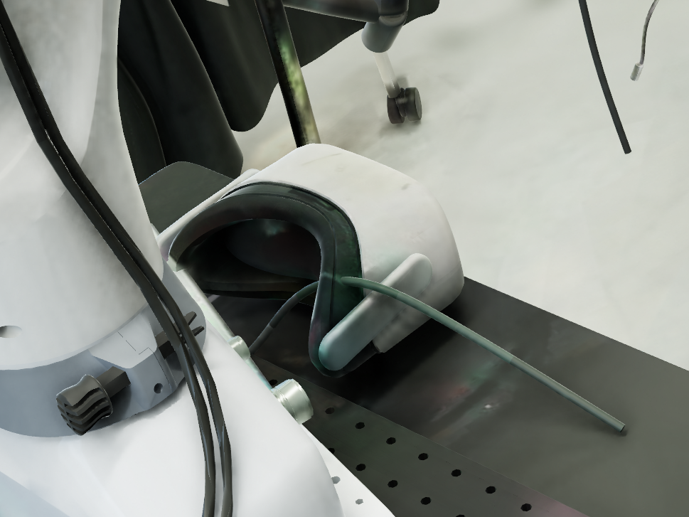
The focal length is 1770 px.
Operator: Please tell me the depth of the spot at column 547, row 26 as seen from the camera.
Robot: 9.7 ft
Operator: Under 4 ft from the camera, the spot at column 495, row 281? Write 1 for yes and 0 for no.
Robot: 0
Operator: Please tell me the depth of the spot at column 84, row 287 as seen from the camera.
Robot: 2.6 ft
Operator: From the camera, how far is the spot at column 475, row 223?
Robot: 8.3 ft
